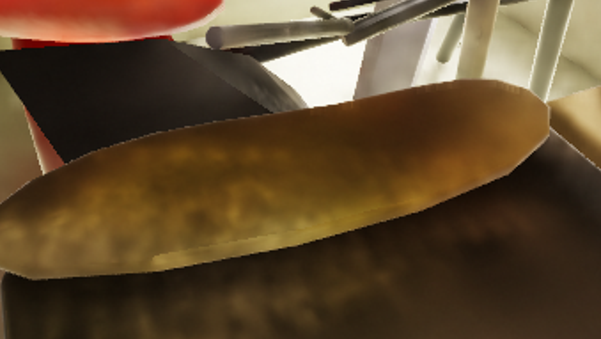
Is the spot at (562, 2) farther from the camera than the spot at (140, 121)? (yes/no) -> yes
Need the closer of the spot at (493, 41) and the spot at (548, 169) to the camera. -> the spot at (548, 169)
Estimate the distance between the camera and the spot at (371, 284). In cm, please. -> 9.4 centimeters
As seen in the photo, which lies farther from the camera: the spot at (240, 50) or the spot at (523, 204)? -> the spot at (240, 50)
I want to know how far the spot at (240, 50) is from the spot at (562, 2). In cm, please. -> 13.9 centimeters
